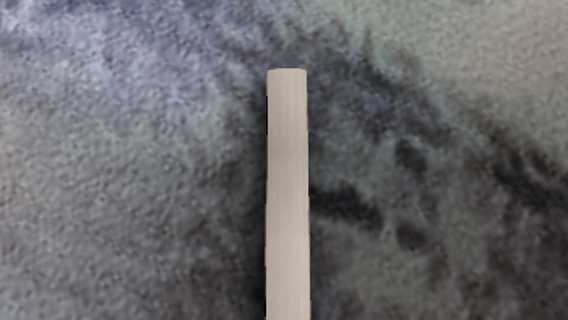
Q1. Please report the distance between the lens and the spot at [90, 161]. Round it.
A1. 13 cm

Q2. Please report the distance between the lens and the spot at [560, 156]. Round it.
A2. 12 cm

Q3. Please report the distance between the lens and the spot at [253, 130]. Round it.
A3. 13 cm

Q4. Please report the distance between the lens and the spot at [365, 125]. Round it.
A4. 13 cm

Q5. Please report the distance between the lens and the spot at [460, 202]. Round it.
A5. 12 cm

Q6. Please report the distance between the lens and the spot at [552, 288]. Round it.
A6. 12 cm

